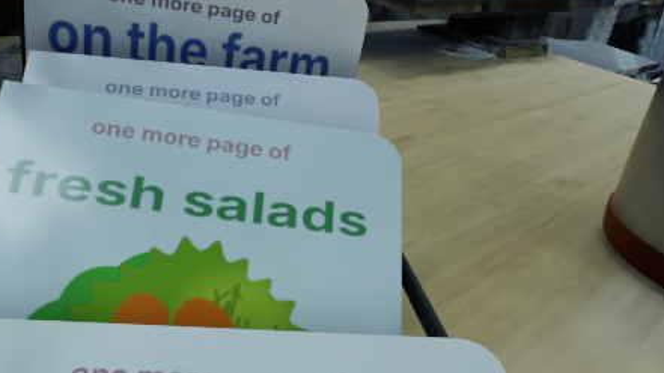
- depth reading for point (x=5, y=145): 128 millimetres
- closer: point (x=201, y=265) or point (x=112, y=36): point (x=201, y=265)
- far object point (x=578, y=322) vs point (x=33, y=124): point (x=578, y=322)
